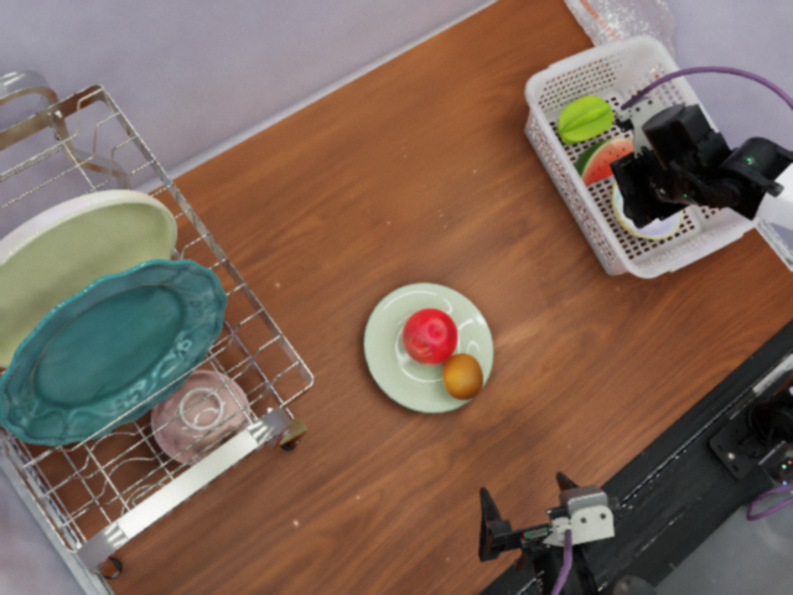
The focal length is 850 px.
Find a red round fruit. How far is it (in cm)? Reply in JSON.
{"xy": [419, 334], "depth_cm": 113.6}
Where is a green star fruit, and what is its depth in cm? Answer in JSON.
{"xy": [575, 129], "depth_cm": 132.7}
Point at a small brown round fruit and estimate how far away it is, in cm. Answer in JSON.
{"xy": [462, 383], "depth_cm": 113.3}
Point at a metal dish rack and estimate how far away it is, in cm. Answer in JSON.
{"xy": [115, 533], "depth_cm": 66.0}
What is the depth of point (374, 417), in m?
1.162
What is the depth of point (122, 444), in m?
1.080
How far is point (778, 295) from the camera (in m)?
1.368
